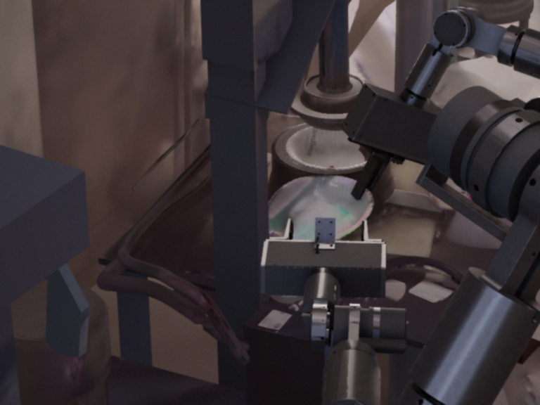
camera to the hose at (431,263) distance pls
Use feet. A rough figure will do.
11

From this vantage point, how far off is the point at (448,85) in feet? A rough figure will do.
12

Does the point at (517,203) appear closer to the camera than the point at (353,216) in this picture? Yes or no?
yes

What's the depth of the point at (500,55) in this frame in feet? A rough figure will do.
10

How much distance separates the camera from the point at (344,67) in feet? A rough figure will do.
11

Give me the range from the camera to the point at (538,223). Use feet. A rough figure will do.
7

the depth at the point at (429,363) in feet? A rough figure will do.
7

